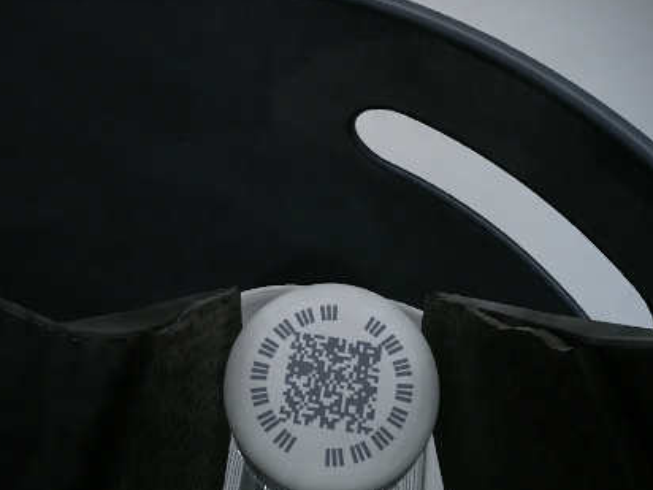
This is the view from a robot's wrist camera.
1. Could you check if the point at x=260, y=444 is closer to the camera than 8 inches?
yep
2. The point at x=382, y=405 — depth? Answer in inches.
3.5 inches
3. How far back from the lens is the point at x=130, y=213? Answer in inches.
6.5 inches
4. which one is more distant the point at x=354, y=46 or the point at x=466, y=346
the point at x=354, y=46
